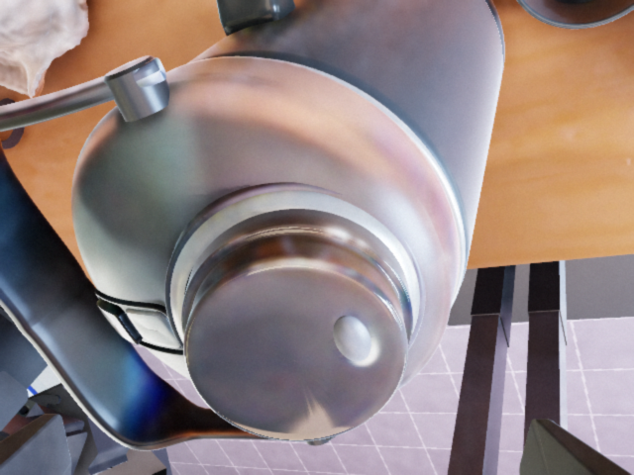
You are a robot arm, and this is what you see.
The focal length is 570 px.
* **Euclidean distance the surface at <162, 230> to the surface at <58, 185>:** 41.3 centimetres
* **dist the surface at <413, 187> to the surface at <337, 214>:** 2.3 centimetres
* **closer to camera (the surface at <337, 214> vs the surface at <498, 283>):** the surface at <337, 214>
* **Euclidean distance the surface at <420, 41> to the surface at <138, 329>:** 14.4 centimetres
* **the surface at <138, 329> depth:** 19.4 centimetres
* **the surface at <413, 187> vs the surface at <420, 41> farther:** the surface at <420, 41>
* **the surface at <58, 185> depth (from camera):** 52.3 centimetres
